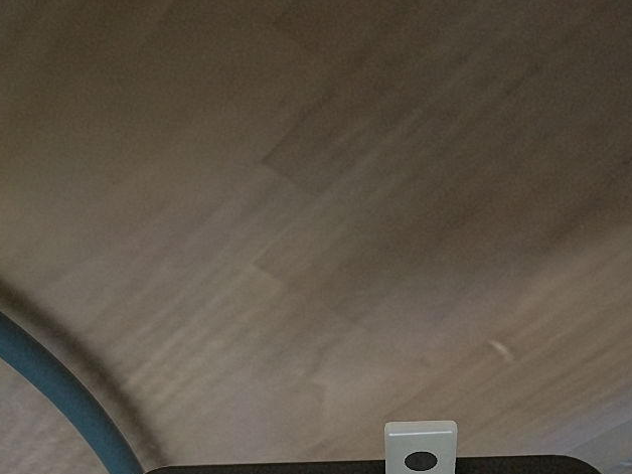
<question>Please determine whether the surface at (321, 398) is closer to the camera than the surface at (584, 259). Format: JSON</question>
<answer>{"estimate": false}</answer>
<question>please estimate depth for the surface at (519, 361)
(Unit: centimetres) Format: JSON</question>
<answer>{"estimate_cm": 20.0}</answer>
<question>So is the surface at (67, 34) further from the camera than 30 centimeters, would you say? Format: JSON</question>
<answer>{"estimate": false}</answer>
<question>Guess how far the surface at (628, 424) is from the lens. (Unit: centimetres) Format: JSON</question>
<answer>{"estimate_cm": 21.7}</answer>
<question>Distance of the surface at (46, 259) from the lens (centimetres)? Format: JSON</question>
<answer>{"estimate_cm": 18.0}</answer>
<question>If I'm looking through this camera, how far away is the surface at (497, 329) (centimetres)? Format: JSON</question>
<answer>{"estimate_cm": 19.1}</answer>
